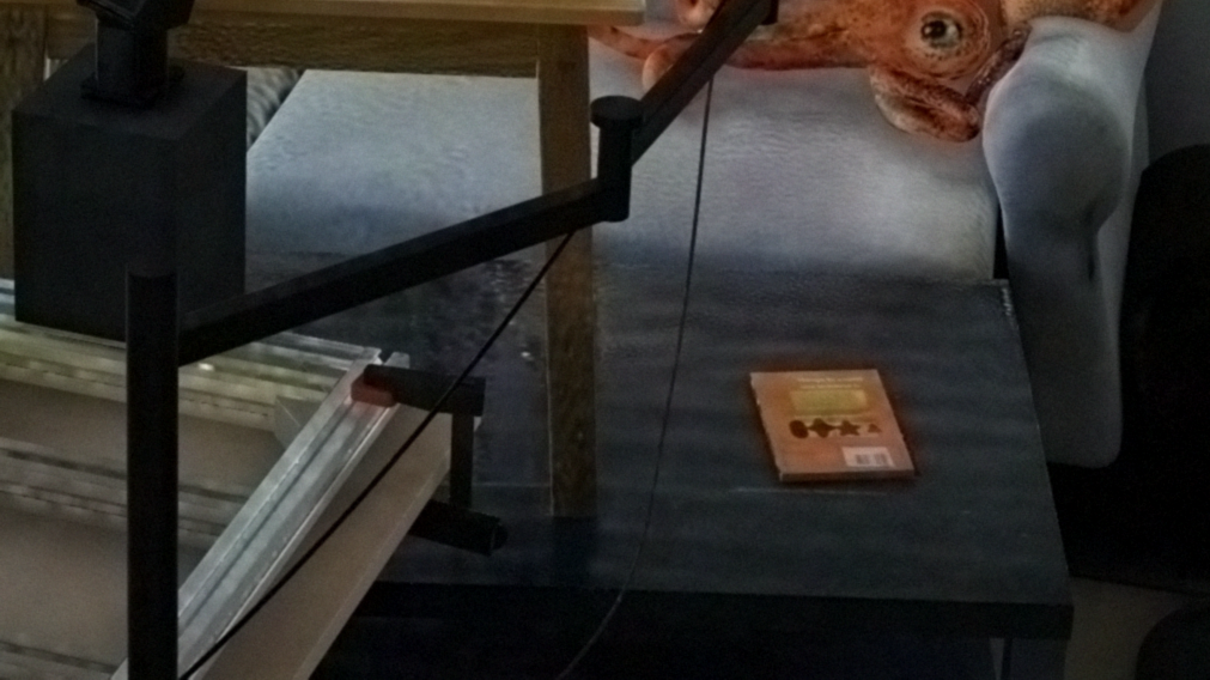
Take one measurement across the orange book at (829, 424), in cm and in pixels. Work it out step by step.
True size ≈ 13.2 cm
Opposite edges: (763, 427), (896, 423)
Size in the image = sqrt((896 - 763)^2 + (427 - 423)^2) = 133 px
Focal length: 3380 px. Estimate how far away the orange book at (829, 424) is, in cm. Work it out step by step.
Distance from the camera = focal length * true size / size in the image = 3380 * 13.2 / 133 = 335.5 cm
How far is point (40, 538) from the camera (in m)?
2.502
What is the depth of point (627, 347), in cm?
343.1
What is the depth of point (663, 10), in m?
4.165
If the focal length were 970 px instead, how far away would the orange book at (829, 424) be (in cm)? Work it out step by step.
Distance from the camera = focal length * true size / size in the image = 970 * 13.2 / 133 = 96.3 cm
